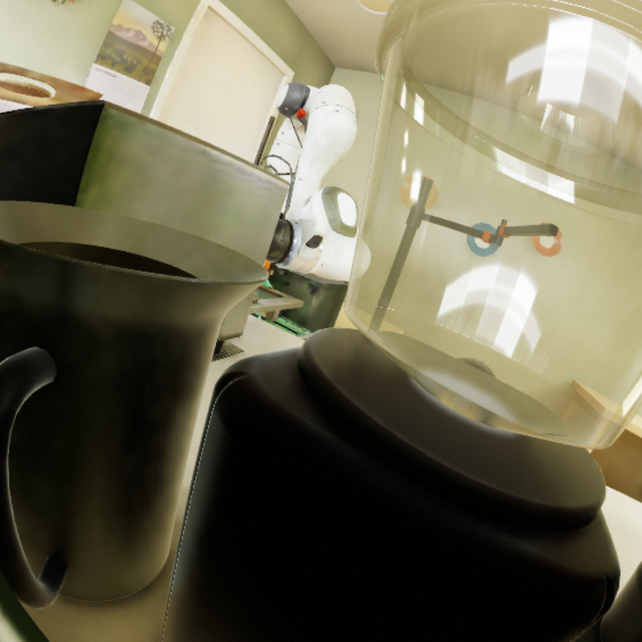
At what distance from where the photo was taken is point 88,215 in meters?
0.164

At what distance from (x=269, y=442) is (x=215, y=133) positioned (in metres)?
2.032

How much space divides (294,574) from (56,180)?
0.298 metres

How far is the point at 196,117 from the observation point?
5.109ft

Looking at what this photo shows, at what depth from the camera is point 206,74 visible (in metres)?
1.463

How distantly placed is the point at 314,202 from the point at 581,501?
22.00 inches

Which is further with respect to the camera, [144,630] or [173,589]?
[144,630]

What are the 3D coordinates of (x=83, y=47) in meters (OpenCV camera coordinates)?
(-0.825, -1.012, 0.863)

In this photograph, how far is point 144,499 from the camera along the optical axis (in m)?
0.124

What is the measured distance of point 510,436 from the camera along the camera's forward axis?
0.084 meters

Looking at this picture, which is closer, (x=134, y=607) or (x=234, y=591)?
(x=234, y=591)

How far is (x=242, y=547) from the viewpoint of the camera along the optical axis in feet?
0.220

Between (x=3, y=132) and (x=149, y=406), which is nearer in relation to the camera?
(x=149, y=406)

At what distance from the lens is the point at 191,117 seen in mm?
1532

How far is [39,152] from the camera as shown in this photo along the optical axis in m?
0.226

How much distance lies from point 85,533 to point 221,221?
322 mm

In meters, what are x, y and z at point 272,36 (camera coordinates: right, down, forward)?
(-0.250, -1.655, 1.675)
